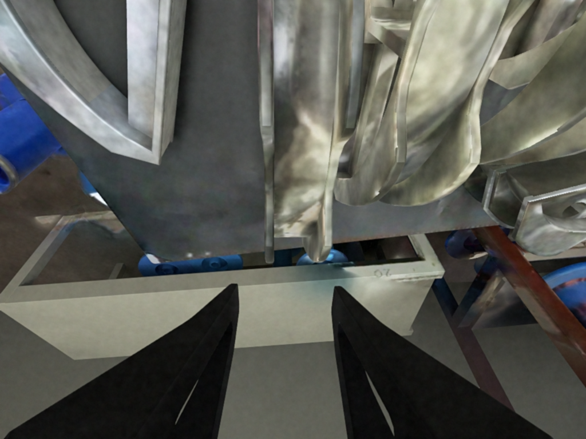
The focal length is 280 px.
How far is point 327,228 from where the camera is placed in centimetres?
12.3

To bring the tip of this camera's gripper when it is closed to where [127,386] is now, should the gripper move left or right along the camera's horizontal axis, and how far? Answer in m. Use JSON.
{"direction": "left", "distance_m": 0.027}

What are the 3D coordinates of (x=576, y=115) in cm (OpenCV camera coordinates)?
(8.2, -3.0, 8.1)

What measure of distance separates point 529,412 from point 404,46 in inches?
79.66

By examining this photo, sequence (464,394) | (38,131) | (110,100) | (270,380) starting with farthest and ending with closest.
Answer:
(270,380)
(38,131)
(110,100)
(464,394)

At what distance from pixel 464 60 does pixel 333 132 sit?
4.5 cm

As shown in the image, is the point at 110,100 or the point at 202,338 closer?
the point at 202,338

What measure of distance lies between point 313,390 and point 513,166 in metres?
1.59

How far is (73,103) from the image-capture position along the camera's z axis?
0.13 m

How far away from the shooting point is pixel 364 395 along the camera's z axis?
0.09 metres

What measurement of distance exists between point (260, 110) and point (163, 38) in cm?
6.7

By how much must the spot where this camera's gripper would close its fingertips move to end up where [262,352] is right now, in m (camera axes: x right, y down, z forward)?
(-0.171, 0.724, 1.481)

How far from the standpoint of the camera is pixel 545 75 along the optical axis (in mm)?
90

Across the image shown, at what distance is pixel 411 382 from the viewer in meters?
0.06

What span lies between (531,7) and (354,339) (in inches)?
6.98

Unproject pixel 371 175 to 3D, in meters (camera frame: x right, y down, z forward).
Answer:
(0.032, -0.018, 0.115)

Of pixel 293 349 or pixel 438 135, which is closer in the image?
pixel 438 135

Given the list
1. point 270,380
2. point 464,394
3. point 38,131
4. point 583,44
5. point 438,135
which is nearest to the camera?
point 464,394

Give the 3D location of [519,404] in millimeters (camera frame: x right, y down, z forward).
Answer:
(1153, 943, 1433)

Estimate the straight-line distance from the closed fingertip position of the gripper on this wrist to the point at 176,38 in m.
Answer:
0.12

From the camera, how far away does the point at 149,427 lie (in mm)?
45

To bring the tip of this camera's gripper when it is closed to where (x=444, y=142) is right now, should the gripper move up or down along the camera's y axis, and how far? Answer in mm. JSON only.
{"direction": "up", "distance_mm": 61}

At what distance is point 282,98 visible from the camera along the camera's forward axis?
0.325ft

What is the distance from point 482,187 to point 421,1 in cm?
17.5

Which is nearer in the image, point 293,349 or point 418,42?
point 418,42

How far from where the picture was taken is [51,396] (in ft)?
4.65

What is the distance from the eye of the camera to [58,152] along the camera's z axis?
2.560 ft
